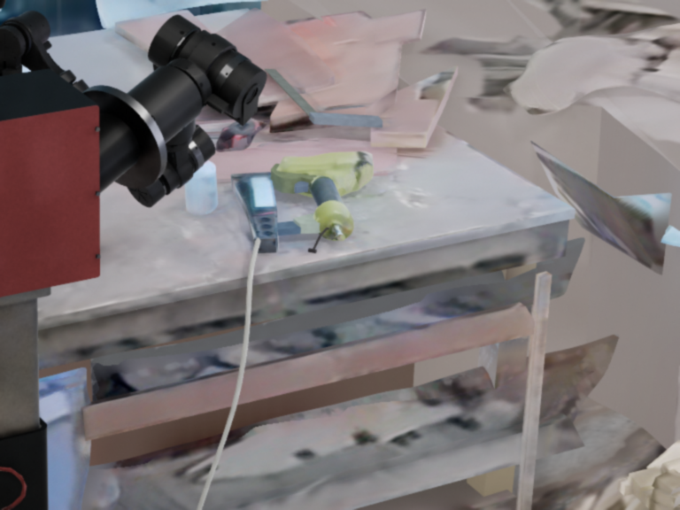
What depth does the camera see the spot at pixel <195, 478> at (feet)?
14.4 ft
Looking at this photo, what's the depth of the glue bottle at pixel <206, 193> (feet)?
14.1 ft
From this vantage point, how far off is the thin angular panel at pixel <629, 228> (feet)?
15.5 ft
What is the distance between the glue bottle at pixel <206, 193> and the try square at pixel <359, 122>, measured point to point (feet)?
1.4 ft
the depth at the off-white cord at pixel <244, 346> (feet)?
13.4 ft
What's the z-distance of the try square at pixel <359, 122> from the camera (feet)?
15.2 ft
